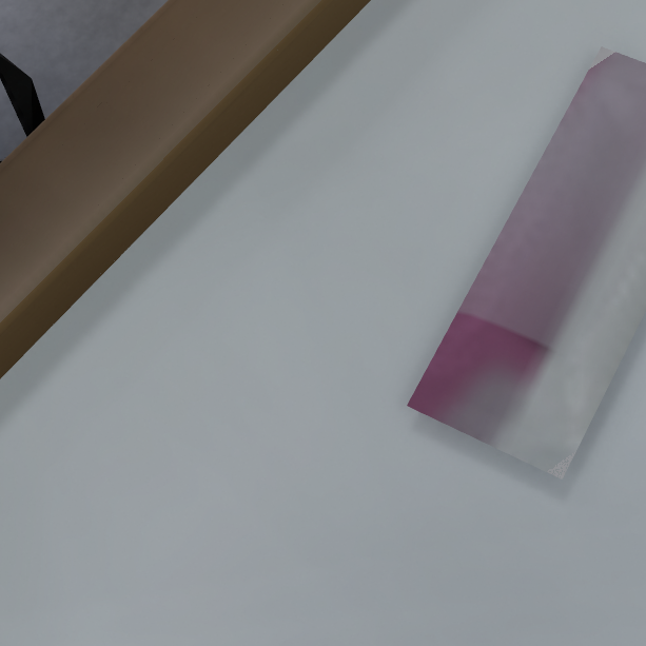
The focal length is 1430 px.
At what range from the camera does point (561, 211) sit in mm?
240

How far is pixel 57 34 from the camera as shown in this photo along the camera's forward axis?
0.602 meters

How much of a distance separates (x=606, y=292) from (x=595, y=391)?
1.7 centimetres

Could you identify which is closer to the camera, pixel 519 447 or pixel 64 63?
pixel 519 447

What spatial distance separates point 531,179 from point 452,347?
34 mm

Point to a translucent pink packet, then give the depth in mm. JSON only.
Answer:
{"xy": [540, 405], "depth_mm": 229}

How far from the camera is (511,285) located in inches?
9.31

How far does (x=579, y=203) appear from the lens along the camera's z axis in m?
0.239

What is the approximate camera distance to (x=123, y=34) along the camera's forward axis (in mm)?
597

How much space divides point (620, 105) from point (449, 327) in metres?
0.050

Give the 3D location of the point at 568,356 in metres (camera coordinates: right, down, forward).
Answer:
(0.040, 0.005, 0.230)

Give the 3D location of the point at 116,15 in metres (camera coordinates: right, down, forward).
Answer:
(-0.086, -0.129, 0.601)

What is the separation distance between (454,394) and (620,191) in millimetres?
45

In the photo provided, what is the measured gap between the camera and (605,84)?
0.249 metres

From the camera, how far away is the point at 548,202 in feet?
0.791

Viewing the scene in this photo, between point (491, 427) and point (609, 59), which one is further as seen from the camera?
point (609, 59)

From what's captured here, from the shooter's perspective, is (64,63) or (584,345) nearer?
(584,345)

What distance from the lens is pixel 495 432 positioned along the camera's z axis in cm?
23.0
